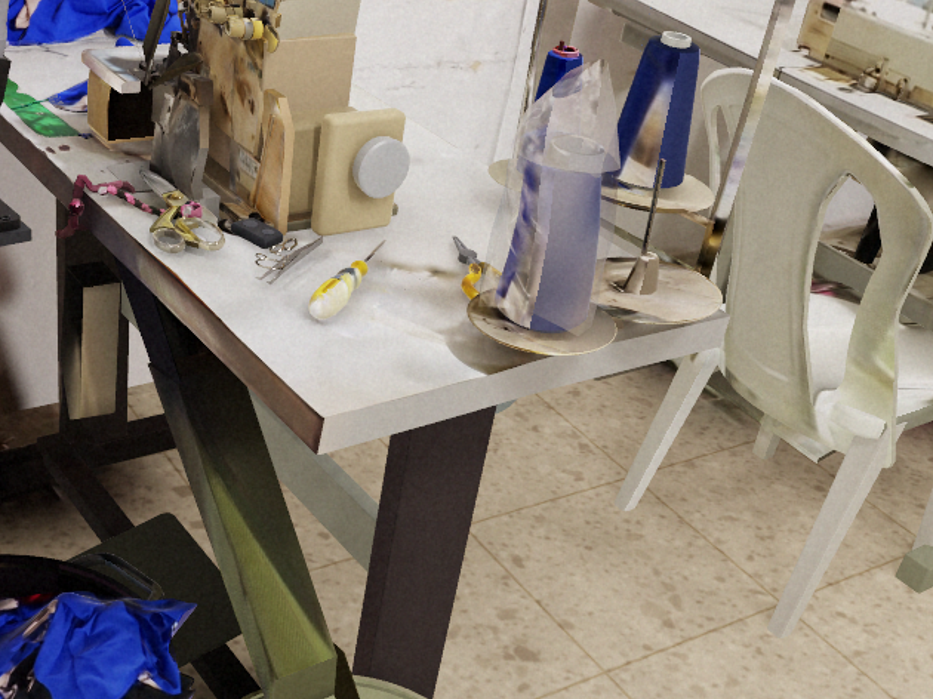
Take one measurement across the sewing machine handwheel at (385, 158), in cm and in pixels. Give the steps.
Actual size ≈ 6.1 cm
Edges: (364, 191), (398, 140)
Size in the image = sqrt((398 - 364)^2 + (191 - 140)^2) = 61 px
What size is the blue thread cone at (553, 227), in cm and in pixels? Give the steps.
Actual size ≈ 22.9 cm
Edges: (530, 330), (592, 60)
Size in the image = sqrt((592 - 530)^2 + (330 - 60)^2) = 277 px
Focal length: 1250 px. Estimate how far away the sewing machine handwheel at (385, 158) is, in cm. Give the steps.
Depth = focal length * actual size / size in the image = 1250 * 6.1 / 61 = 125.0 cm
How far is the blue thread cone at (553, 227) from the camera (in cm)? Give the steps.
Depth = focal length * actual size / size in the image = 1250 * 22.9 / 277 = 103.3 cm
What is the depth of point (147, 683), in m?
1.193
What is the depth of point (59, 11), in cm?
169.3
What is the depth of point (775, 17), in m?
1.127
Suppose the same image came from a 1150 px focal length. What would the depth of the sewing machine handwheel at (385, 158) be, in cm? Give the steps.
Depth = focal length * actual size / size in the image = 1150 * 6.1 / 61 = 115.0 cm
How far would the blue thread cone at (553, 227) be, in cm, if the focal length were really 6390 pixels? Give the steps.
Depth = focal length * actual size / size in the image = 6390 * 22.9 / 277 = 528.3 cm
